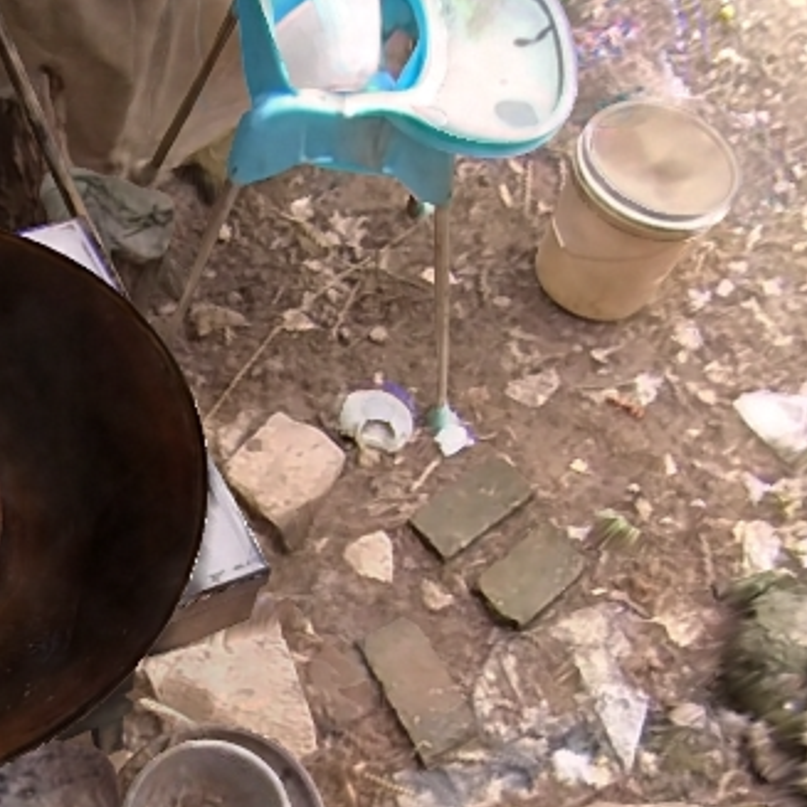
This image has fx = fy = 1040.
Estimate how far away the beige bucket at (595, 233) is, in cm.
203.0
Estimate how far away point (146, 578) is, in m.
0.867
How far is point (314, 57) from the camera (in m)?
1.699
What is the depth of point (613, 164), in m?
1.936
